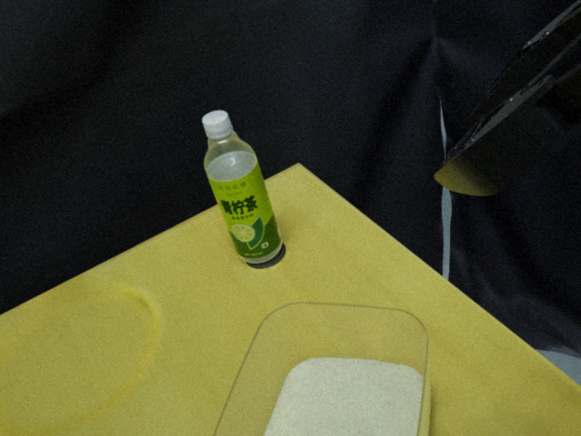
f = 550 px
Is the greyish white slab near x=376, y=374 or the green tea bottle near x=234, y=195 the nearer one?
The greyish white slab is closer to the camera.
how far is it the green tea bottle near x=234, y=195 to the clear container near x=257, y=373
9 in or so.
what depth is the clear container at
I'd estimate 20 in.
